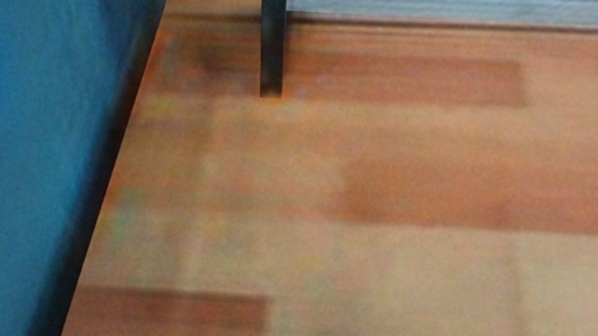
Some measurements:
Question: Can you tell how far point (233, 214) is from the camera? (Unit: cm) Reply in plain English.
Answer: Measured from the camera, point (233, 214) is 22.9 cm away.

Question: Could you check if point (97, 249) is closer to the camera than 10 cm? Answer yes or no.
Answer: no

Question: What distance is point (194, 207) from the camera at? (Unit: cm) Reply in plain English.
Answer: Looking through the camera, point (194, 207) is about 23.1 cm away.

Question: Distance from camera to point (27, 309): does it exceed 36 cm? Answer yes or no.
Answer: no

Question: Measure point (437, 228) to point (307, 332), straight line. (Unit: cm) Reply in plain English.
Answer: The 3D distance between point (437, 228) and point (307, 332) comes to 6.0 cm.

